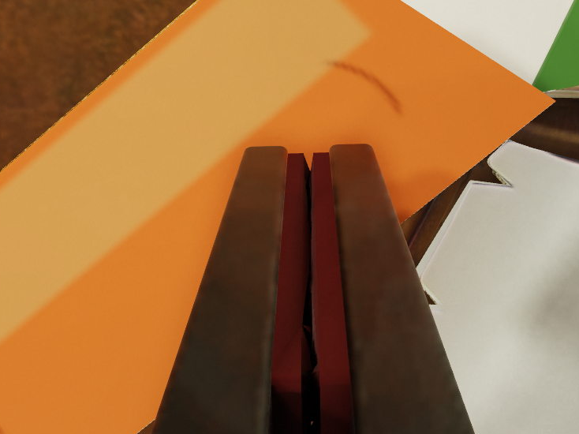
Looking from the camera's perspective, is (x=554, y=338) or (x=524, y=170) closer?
(x=554, y=338)

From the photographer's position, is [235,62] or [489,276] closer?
[235,62]

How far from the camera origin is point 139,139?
0.089m

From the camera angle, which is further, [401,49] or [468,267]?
[468,267]

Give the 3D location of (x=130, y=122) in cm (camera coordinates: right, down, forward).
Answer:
(-2.5, -1.5, 8.9)

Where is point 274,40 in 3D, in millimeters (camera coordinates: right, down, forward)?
(-2, -27, 87)

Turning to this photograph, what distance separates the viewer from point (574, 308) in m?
0.373

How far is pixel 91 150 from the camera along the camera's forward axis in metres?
0.090

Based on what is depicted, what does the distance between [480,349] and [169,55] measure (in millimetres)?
364

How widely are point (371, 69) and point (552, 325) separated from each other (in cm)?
34.8

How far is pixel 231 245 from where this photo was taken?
5.1 centimetres

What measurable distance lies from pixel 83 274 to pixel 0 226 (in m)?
0.017

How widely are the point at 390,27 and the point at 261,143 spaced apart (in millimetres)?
26

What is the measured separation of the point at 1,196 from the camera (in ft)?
0.302

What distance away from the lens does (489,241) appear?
43.1 centimetres

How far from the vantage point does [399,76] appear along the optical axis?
8.3cm

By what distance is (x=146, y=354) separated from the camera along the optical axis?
0.084 m

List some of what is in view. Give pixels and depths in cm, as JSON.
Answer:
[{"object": "flattened white carton", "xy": [427, 258], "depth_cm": 45.9}]
